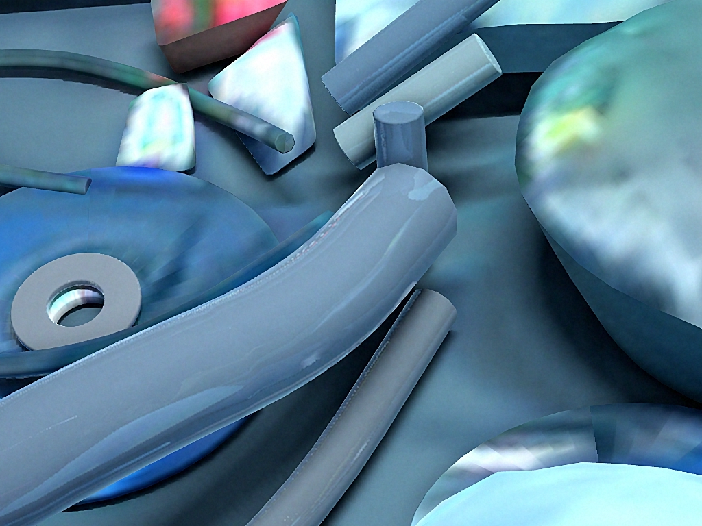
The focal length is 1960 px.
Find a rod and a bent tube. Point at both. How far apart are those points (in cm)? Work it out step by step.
Rod: at (346, 76), depth ~ 46.0 cm
Bent tube: at (41, 456), depth ~ 36.5 cm
Offset across the image ~ 9.8 cm
Depth offset = 46.0 - 36.5 = 9.5 cm
Total distance = sqrt(offset across the image**2 + depth offset**2) = sqrt(9.8**2 + 9.5**2) = 13.6 cm
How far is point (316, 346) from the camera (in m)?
0.402
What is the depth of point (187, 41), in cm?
51.2
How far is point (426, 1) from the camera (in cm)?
45.8
